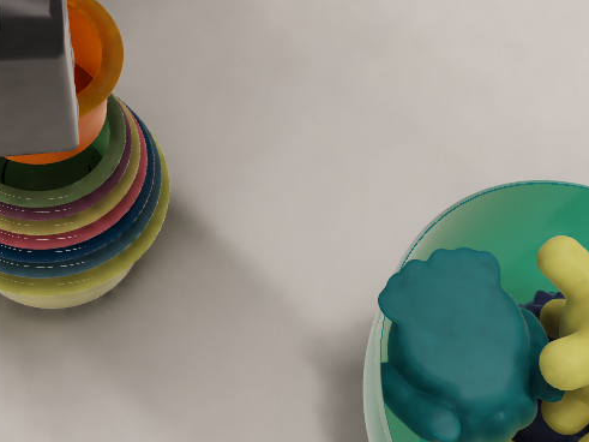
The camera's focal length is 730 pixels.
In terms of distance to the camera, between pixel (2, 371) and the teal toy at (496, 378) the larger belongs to pixel (2, 371).
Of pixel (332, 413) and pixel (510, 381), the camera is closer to pixel (510, 381).
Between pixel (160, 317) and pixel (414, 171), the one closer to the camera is pixel (160, 317).
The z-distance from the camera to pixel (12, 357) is 28.1 cm.
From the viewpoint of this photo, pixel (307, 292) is 32.0 cm away.
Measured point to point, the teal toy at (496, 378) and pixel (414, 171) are 16.1 cm apart.
